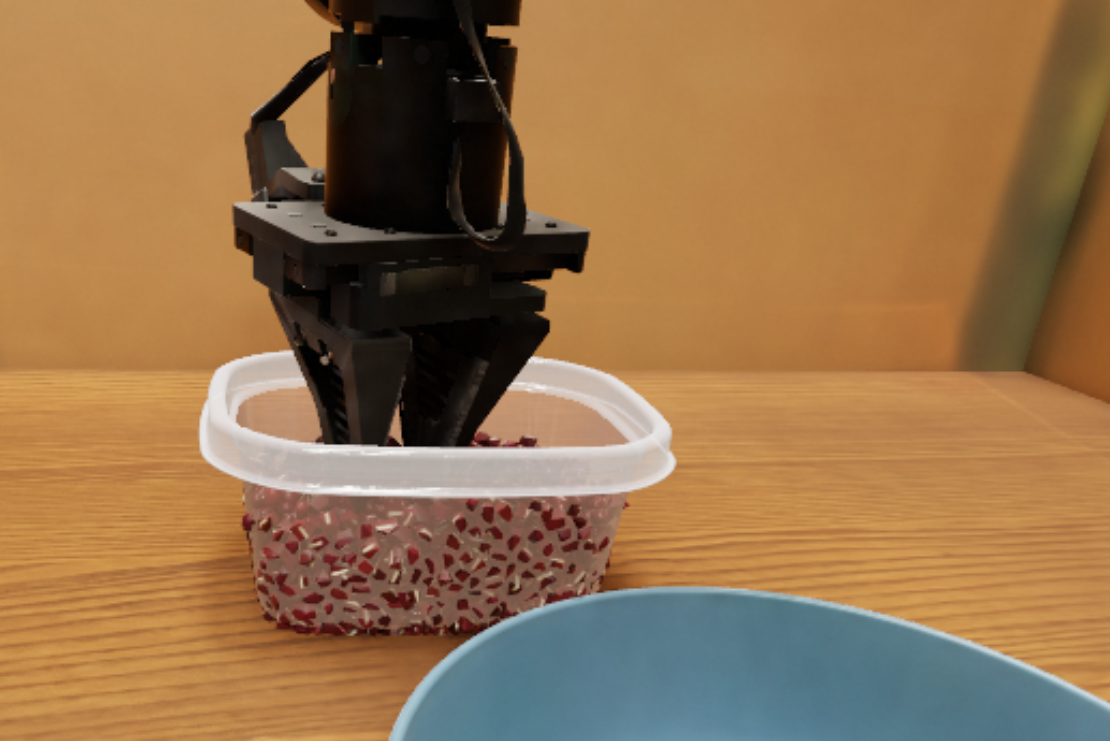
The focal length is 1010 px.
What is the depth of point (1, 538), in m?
0.399
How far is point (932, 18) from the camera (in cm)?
65.2
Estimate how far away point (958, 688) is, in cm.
24.0
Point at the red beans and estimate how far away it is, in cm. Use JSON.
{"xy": [417, 628], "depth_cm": 35.2}
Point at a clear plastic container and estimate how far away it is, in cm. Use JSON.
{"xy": [263, 391], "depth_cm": 38.9}
